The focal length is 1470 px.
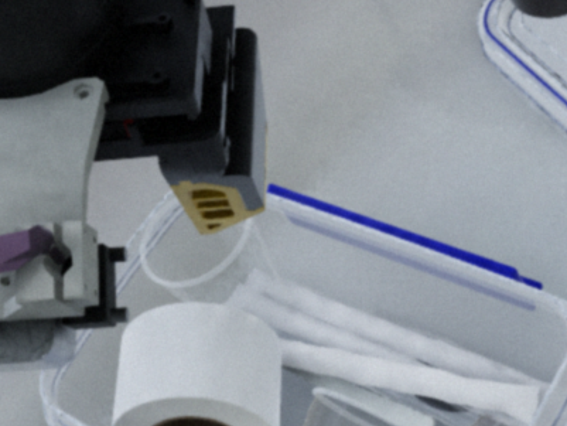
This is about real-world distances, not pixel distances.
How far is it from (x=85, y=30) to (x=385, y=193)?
262mm

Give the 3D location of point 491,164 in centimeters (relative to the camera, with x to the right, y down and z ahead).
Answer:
(8.8, -2.1, 62.9)

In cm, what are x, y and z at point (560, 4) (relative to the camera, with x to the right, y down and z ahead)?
(11.8, -8.9, 62.8)

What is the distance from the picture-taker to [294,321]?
1.970 feet

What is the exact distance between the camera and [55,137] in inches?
15.70

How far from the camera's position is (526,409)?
0.531 metres

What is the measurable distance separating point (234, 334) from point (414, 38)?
201mm

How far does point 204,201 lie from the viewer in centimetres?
46.9

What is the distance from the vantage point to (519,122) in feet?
2.089

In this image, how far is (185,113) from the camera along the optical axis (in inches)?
16.83

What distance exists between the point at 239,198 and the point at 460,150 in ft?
0.673

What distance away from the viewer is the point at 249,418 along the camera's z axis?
1.800 ft

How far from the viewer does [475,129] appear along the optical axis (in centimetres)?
64.4
